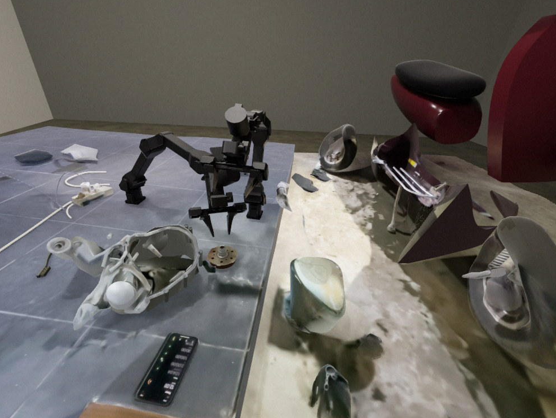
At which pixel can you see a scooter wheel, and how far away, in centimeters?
(521, 260), 63.2 centimeters

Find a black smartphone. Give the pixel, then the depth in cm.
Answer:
(159,372), 53.9 cm

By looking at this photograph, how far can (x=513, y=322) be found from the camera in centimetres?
74.0

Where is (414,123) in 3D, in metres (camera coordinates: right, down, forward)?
(0.748, -0.465, 1.386)

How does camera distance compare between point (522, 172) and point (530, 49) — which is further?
point (522, 172)

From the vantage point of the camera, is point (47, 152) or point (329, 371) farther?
point (47, 152)

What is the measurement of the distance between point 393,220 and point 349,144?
66.0 cm

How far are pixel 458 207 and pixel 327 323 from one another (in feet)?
2.362

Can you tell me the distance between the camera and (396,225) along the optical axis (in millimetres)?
1357

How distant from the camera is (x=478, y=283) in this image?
926 millimetres

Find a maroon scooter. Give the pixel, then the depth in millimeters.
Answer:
[447, 88], 1225 millimeters

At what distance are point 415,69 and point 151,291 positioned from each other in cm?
180.2

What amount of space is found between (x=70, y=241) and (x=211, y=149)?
103.7 centimetres

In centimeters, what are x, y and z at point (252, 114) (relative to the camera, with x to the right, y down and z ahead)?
(-7.6, -27.8, 74.5)

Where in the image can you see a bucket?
[314, 275]

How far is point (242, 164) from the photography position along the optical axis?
2.286 ft

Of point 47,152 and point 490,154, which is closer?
point 490,154

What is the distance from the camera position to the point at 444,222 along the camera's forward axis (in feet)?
3.454

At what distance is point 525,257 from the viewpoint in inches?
24.49

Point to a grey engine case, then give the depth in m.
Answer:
(163, 265), 0.732 m

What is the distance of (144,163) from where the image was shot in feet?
3.250

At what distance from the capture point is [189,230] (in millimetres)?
713
